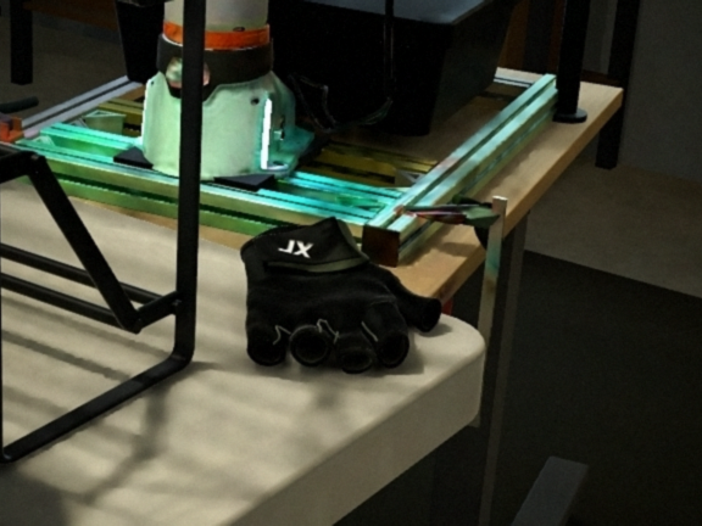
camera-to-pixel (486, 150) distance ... 1.78 metres
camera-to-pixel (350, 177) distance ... 1.74 metres
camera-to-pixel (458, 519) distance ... 2.03 metres
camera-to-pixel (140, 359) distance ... 0.96 metres
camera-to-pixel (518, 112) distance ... 1.98 metres
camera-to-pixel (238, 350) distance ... 0.98 metres
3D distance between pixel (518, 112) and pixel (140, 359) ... 1.11 metres
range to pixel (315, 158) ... 1.75 metres
